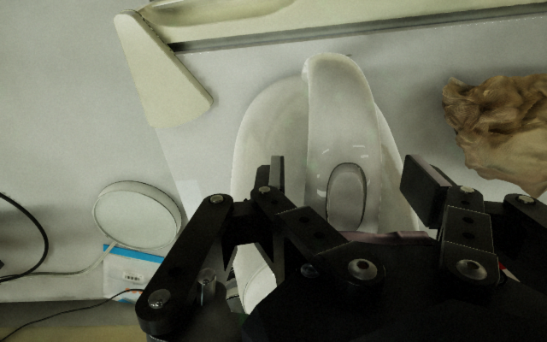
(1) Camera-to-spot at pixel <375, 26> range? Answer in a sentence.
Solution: It's 29.1cm away.
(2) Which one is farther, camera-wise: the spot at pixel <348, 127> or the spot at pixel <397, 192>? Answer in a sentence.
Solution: I'd go with the spot at pixel <397, 192>.
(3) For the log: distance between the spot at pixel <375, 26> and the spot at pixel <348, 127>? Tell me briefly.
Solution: About 20.6cm.
